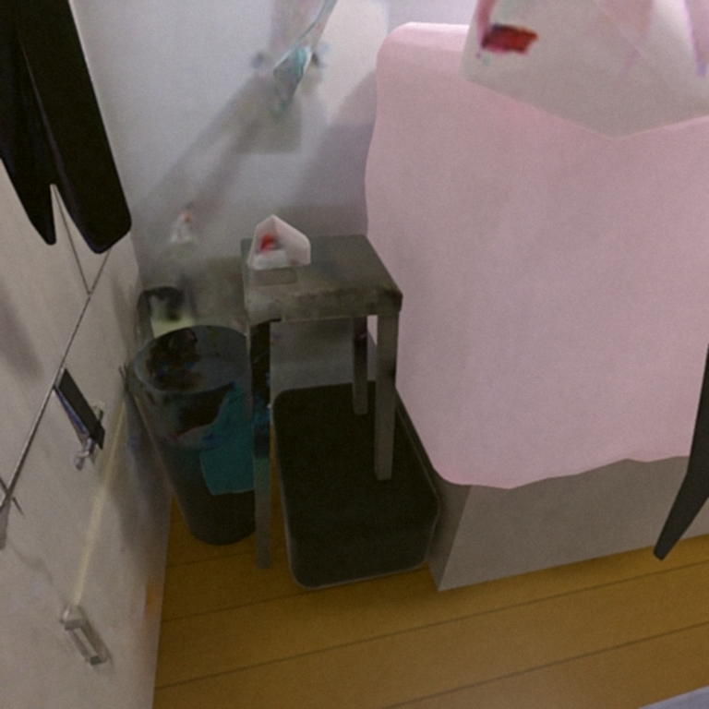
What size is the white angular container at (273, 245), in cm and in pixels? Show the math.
Physical size ~ 8.2 cm
Opposite edges: (252, 242), (309, 242)
Size in the image = 309 - 252 = 57 px
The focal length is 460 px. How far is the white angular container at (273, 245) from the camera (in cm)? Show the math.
Depth = focal length * physical size / size in the image = 460 * 8.2 / 57 = 66.2 cm
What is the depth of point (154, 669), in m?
0.874
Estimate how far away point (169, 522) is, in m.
1.125
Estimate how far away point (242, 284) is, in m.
1.140
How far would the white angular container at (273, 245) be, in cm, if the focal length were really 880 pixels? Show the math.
Depth = focal length * physical size / size in the image = 880 * 8.2 / 57 = 126.6 cm
